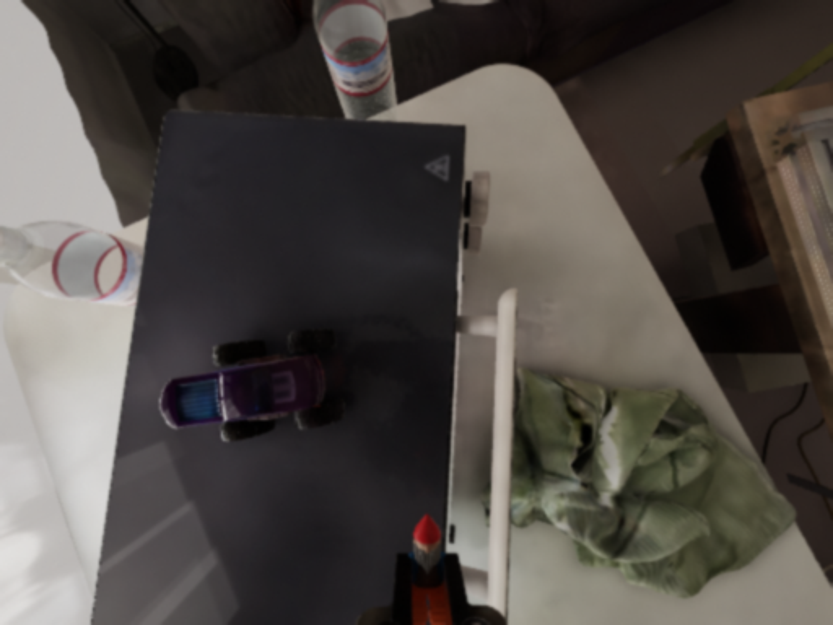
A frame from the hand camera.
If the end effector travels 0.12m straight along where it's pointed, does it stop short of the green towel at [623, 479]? Yes.
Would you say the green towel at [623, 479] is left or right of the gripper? Right.
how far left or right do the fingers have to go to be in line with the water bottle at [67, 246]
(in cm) Left 27.2cm.
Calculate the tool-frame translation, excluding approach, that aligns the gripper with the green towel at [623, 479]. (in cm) Right 22.0cm; down 4.0cm.
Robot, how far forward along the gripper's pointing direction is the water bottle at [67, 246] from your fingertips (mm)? Around 82mm.
